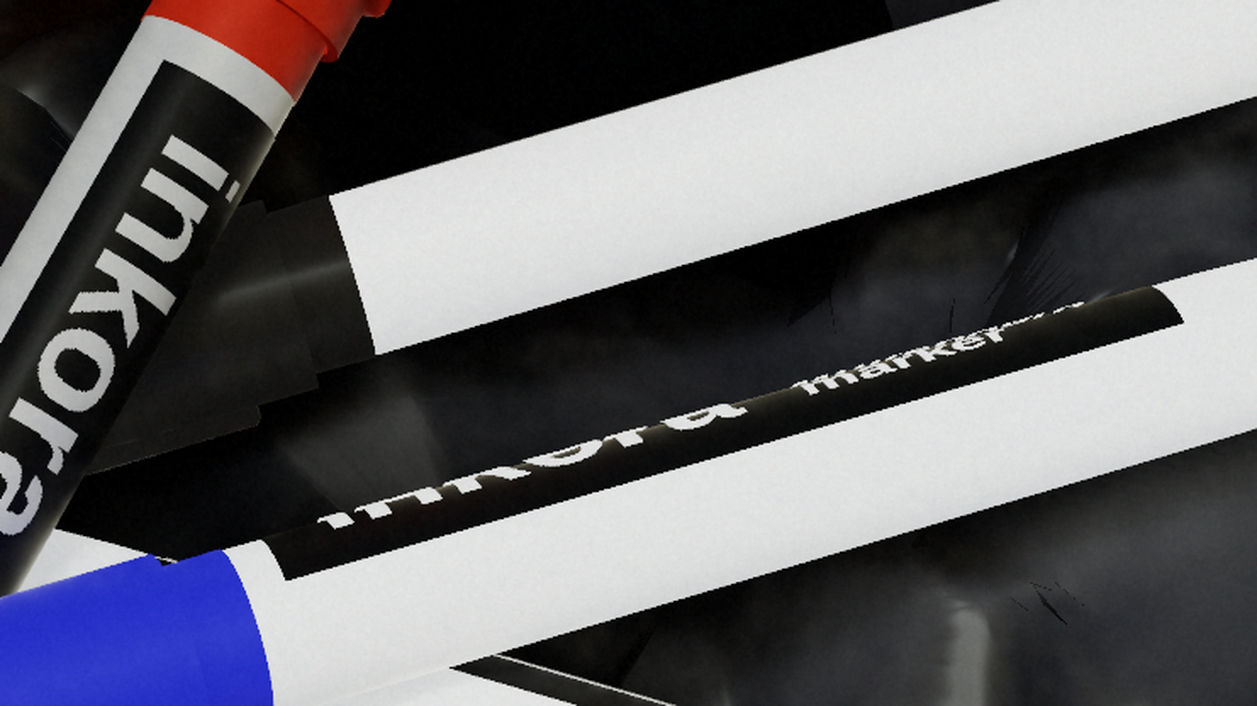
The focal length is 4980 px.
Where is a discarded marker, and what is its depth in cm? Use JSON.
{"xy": [1252, 360], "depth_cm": 38.4}
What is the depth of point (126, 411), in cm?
38.5
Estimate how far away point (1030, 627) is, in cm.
39.4
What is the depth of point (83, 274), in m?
0.370
